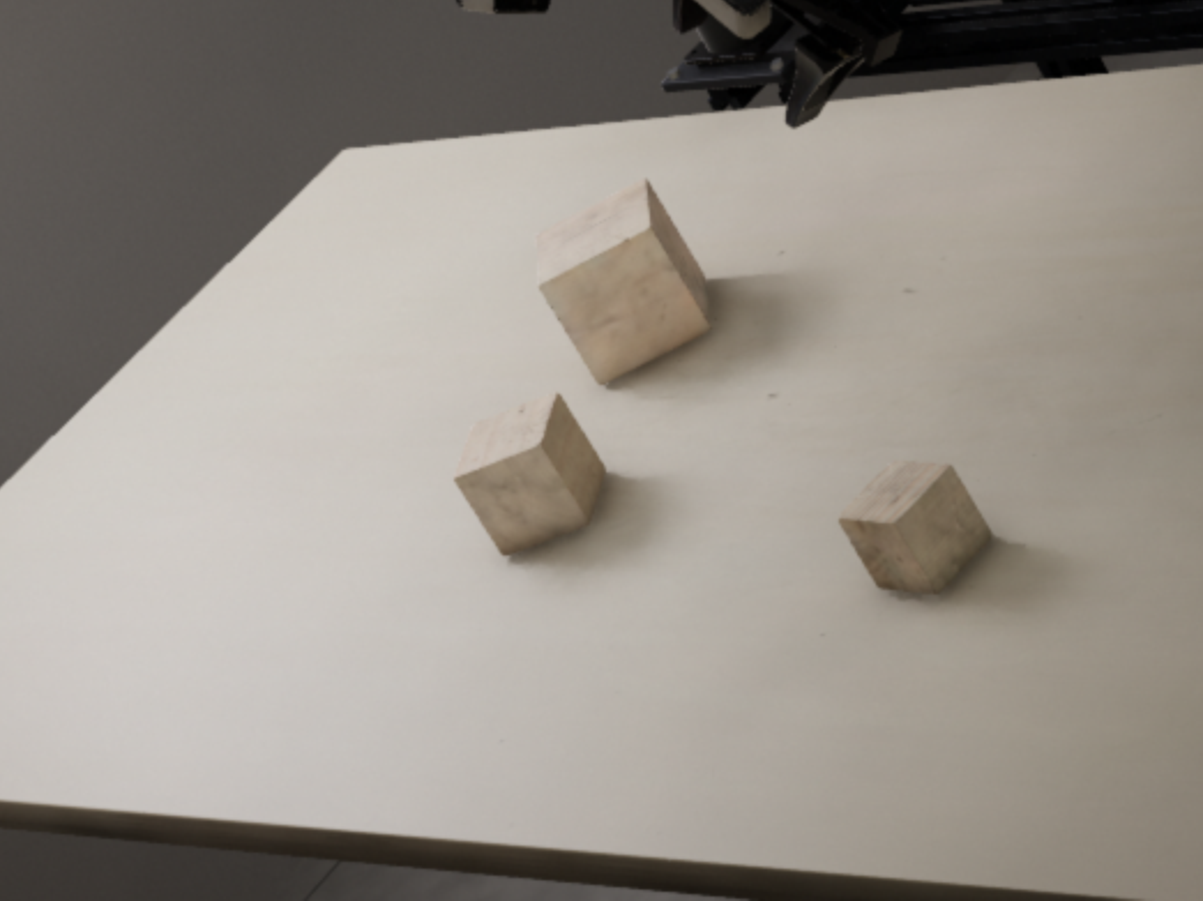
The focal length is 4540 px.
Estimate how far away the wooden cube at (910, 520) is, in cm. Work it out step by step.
Physical span: about 7.4 cm
Endpoints: (881, 470), (949, 584)
Apparent span = sqrt((949 - 881)^2 + (584 - 470)^2) = 133 px
Depth = focal length * physical span / apparent span = 4540 * 7.4 / 133 = 252.6 cm
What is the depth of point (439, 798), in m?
2.481
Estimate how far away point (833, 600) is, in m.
2.436
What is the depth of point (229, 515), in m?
2.945
